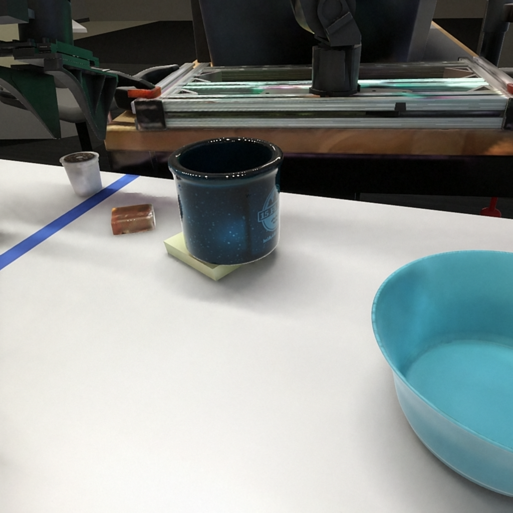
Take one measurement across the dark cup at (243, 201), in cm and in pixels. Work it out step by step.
True size ≈ 9.3 cm
Opposite edges: (177, 201), (280, 201)
Size in the image = 280 - 177 = 103 px
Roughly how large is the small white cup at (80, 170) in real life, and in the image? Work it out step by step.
True size ≈ 6.0 cm
Opposite edges: (78, 152), (83, 195)
Size in the image = √((83 - 78)² + (195 - 152)²) = 43 px
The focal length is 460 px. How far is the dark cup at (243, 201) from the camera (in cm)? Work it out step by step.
Depth = focal length · true size / size in the image = 460 · 9.3 / 103 = 41.5 cm
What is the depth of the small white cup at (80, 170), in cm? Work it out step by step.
Depth = focal length · true size / size in the image = 460 · 6.0 / 43 = 64.2 cm
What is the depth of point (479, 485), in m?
0.256
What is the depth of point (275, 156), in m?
0.406
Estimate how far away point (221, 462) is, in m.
0.274
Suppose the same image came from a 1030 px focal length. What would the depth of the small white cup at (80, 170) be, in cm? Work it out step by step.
Depth = focal length · true size / size in the image = 1030 · 6.0 / 43 = 143.7 cm
